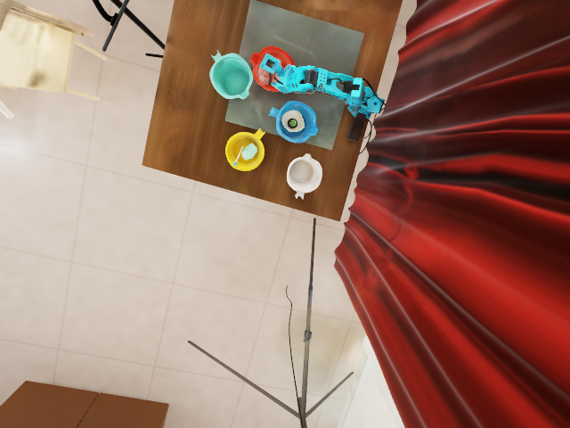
Compared with the white mug shaped bin located at <302, 176>, is the surface at <450, 275> closer to the camera? (Y/N)

Y

Compared with the surface at <448, 23>, is the surface at <517, 411> closer to the camera? (Y/N)

Y

Compared with the surface at <353, 142>, is the surface at <442, 405> closer to the camera? (Y/N)

Y

